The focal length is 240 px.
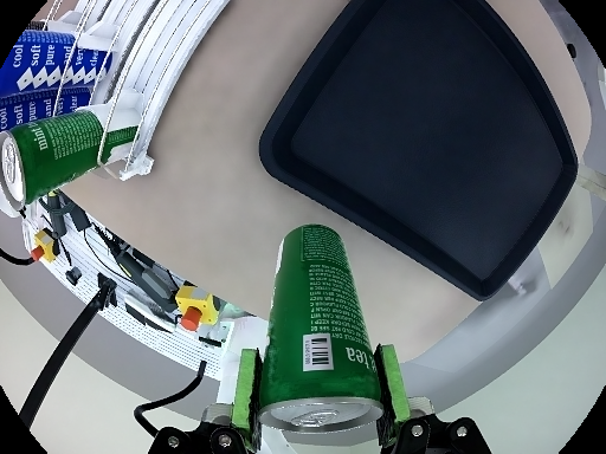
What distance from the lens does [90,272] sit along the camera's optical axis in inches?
19.19

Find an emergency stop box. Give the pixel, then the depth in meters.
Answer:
(44, 248), 0.386 meters

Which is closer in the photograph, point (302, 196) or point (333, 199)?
point (333, 199)

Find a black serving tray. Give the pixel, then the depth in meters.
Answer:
(449, 84), 0.162 meters

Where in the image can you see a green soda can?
(313, 303)

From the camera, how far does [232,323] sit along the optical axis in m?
0.47

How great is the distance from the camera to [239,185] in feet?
0.71

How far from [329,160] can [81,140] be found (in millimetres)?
202

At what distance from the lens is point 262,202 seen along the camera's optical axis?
0.22m

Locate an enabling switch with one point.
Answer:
[153, 283]

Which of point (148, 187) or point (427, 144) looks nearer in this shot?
point (427, 144)

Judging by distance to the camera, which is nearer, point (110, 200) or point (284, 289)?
point (284, 289)

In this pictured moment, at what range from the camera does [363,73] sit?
165 mm

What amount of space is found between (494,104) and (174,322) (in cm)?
77.6

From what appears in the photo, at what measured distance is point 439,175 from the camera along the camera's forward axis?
20.5cm

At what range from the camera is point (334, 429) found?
0.279ft

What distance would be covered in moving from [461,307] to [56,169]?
1.615 ft

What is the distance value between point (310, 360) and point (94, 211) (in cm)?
32.5

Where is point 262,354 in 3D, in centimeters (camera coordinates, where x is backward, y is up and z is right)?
(-40.5, -24.6, -7.9)

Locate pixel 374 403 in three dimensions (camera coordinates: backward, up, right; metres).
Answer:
(-0.065, -0.063, 0.026)

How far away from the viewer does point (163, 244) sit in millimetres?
247
